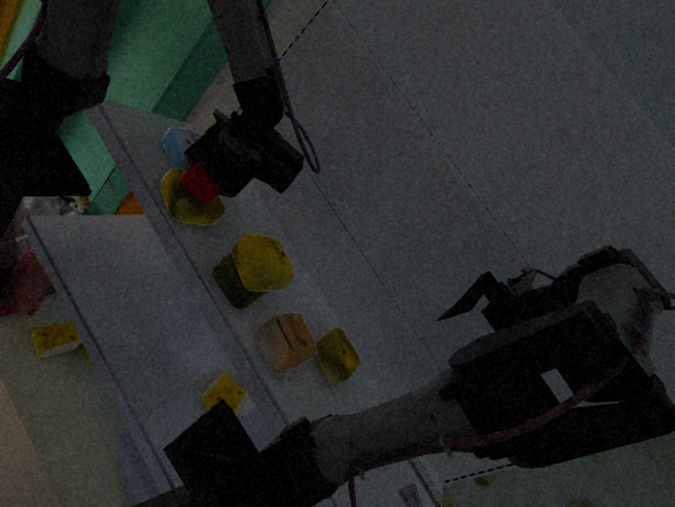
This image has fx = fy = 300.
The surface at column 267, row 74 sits 38.6cm from the camera.
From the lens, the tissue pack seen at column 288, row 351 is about 55.4cm away.
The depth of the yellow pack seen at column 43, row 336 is 107.3cm.
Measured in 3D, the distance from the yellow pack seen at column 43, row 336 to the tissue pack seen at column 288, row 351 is 109.8cm.
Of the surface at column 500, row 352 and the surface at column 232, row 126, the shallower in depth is the surface at column 500, row 352.
